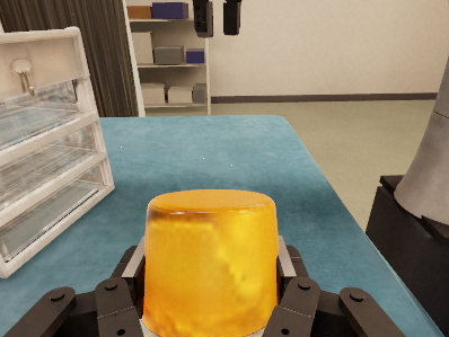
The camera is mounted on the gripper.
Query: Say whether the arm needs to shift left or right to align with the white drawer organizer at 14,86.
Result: left
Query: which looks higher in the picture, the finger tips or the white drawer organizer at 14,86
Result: the white drawer organizer at 14,86
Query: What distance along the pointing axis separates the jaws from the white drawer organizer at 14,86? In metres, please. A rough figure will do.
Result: 0.21 m
